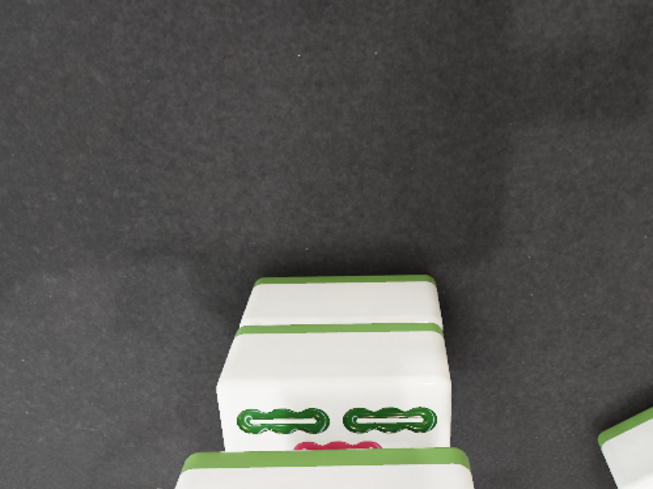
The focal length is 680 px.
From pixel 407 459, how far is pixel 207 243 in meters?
0.081

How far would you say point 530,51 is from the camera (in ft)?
0.458

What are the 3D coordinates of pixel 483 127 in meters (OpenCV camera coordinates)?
(0.034, -0.026, 0.147)

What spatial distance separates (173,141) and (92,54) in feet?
0.080

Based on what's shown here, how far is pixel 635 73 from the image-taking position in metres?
0.140

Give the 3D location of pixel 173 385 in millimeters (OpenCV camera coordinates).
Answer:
(-40, 37, 181)

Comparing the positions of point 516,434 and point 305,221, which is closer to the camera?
point 305,221

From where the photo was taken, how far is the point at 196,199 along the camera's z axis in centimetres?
15.9

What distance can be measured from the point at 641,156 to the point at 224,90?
0.093m

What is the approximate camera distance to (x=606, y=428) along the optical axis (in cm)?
17.7

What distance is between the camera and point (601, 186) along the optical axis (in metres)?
0.150

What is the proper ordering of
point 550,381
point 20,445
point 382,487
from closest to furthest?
point 382,487, point 550,381, point 20,445

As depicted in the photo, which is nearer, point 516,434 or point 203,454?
point 203,454

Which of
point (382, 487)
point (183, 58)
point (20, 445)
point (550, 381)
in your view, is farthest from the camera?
point (20, 445)

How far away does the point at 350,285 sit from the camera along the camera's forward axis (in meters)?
0.158

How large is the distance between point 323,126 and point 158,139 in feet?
0.122

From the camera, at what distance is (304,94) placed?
0.147m

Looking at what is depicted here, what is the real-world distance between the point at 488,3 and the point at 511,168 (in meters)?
0.036

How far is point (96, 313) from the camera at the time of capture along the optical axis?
17.4 cm

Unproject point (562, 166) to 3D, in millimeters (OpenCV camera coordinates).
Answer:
(53, -17, 149)

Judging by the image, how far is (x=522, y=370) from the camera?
172 mm

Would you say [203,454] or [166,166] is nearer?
[203,454]

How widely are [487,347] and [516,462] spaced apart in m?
0.038
